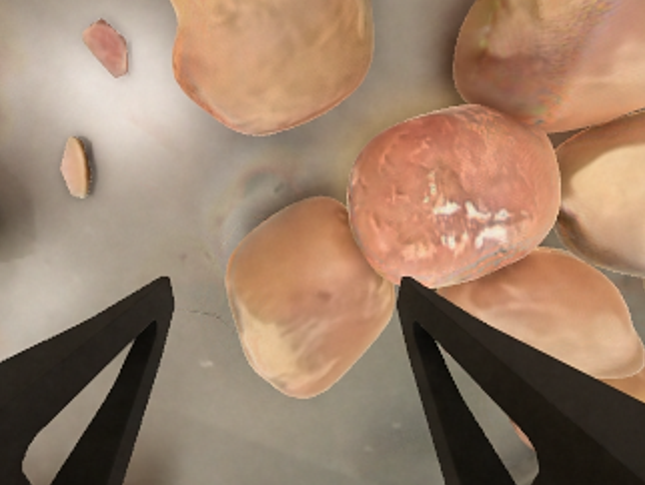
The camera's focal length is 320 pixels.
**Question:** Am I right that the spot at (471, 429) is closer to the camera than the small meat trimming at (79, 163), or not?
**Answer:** Yes

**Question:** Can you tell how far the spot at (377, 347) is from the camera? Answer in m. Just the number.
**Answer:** 0.412

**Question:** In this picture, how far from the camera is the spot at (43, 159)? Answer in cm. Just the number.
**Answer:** 23.7

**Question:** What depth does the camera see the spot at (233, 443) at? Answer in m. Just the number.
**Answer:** 0.503

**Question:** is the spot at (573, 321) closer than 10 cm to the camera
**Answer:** No

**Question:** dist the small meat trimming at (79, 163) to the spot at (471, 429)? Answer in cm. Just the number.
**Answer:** 30.2

